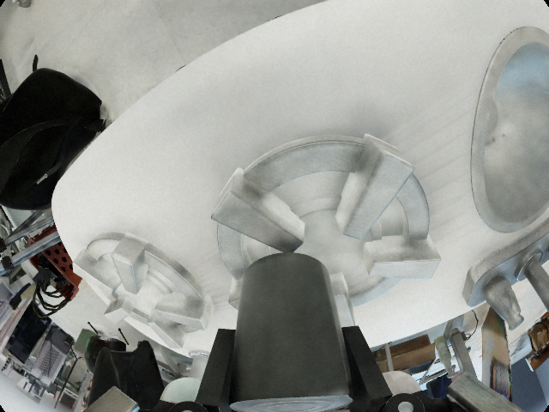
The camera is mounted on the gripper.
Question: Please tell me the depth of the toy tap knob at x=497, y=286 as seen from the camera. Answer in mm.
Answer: ~124 mm

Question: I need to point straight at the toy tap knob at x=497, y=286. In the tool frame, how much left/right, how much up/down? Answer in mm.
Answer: right 183 mm; down 17 mm

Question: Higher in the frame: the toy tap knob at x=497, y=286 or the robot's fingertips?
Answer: the toy tap knob at x=497, y=286

